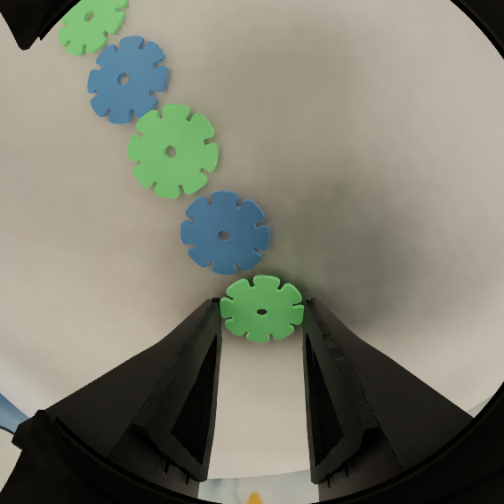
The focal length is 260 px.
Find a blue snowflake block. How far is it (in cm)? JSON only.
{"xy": [110, 56], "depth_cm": 6.4}
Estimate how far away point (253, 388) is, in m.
0.14
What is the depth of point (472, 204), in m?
0.08
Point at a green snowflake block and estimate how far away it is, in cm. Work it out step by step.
Pixel: (241, 324)
Endpoints: (221, 316), (301, 301)
Size in pixels = √((301 − 221)² + (316 − 301)²) = 81 px
Physical size ≈ 3.2 cm
Distance = focal length × physical size ÷ size in pixels = 260 × 3.2 ÷ 81 = 10.3 cm
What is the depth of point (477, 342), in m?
0.12
